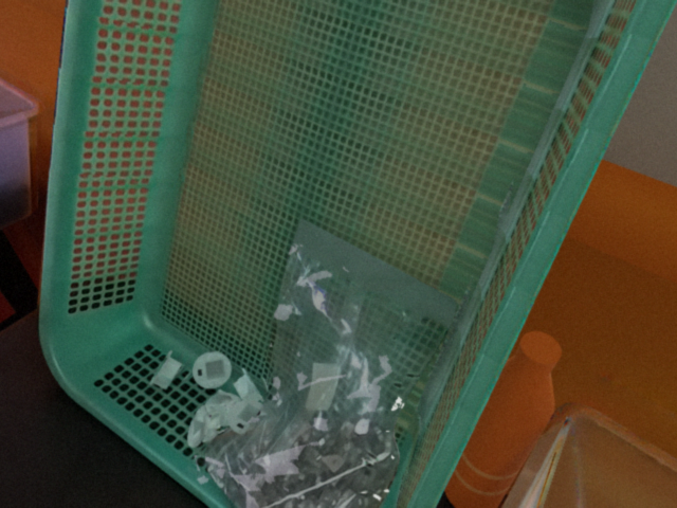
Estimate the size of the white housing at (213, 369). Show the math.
Actual span ≈ 3.6 cm
Opposite edges: (192, 369), (231, 369)
Apparent span = 231 - 192 = 39 px
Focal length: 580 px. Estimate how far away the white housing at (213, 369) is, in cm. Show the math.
Depth = focal length × actual span / apparent span = 580 × 3.6 / 39 = 53.5 cm
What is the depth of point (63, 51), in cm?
44.6
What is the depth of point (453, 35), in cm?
40.6
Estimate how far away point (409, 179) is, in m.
0.443
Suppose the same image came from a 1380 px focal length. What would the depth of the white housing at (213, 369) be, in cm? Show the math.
Depth = focal length × actual span / apparent span = 1380 × 3.6 / 39 = 127.4 cm
